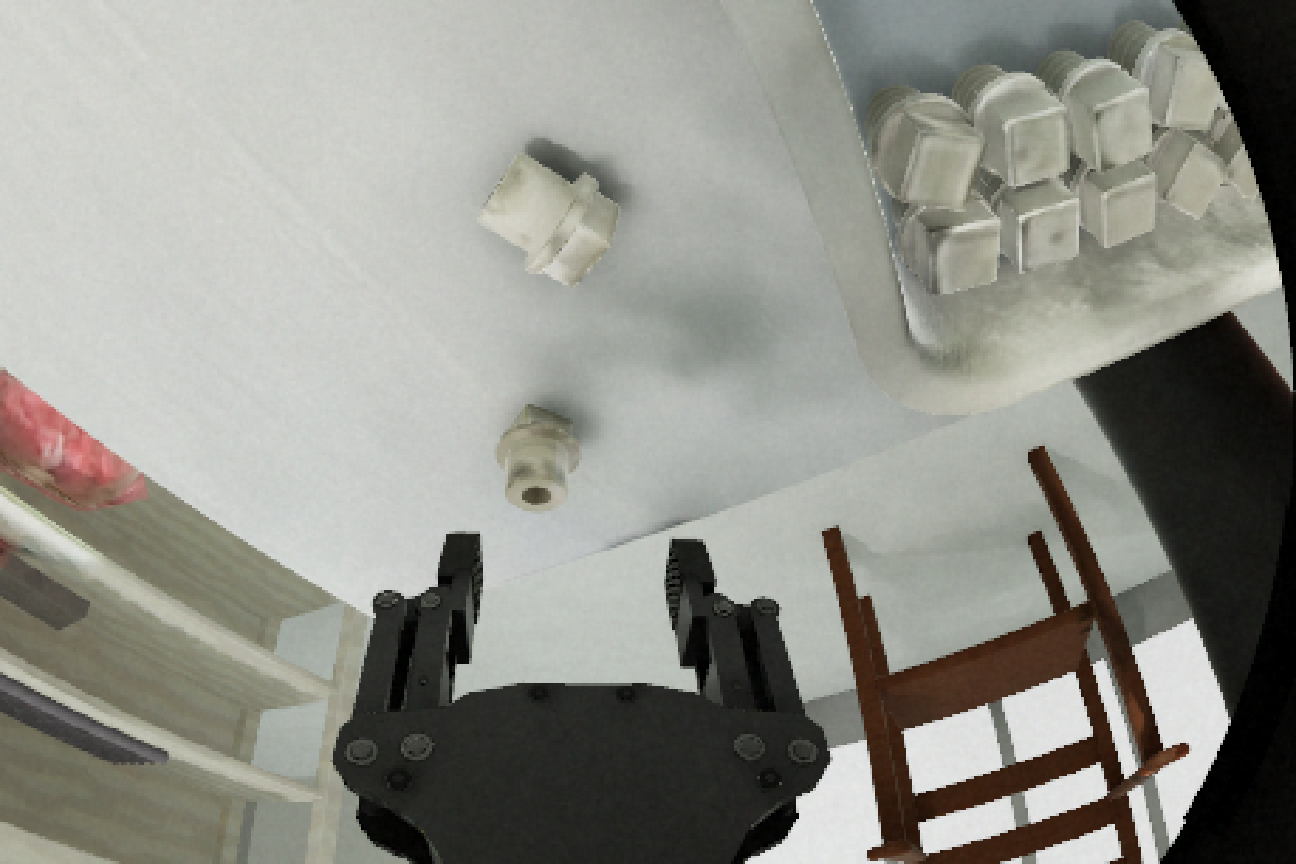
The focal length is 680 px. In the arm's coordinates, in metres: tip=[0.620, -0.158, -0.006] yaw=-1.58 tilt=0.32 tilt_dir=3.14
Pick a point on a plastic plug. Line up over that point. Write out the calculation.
Plastic plug: at (532, 470)
Spot straight below the gripper: (573, 396)
Error right in the picture ≈ -0.013 m
Error up in the picture ≈ -0.004 m
Picture right, in the arm's axes = (cos(yaw), sin(yaw)) = (cos(-1.58), sin(-1.58)) = (-0.009, -1.000)
Picture up, in the arm's axes = (-sin(yaw), cos(yaw)) = (1.000, -0.009)
Move = error right × picture right + error up × picture up = -0.013 × (-0.009, -1.000) + (-0.004) × (1.000, -0.009) = (-0.004, 0.013) m
Goal = tip + move = (0.620, -0.158) + (-0.004, 0.013) = (0.616, -0.145) m
Distance to move = √((-0.004)² + 0.013²) = 0.014 m
Lined up before the move (within 0.02 m)? 0.014 < 0.02, so yes
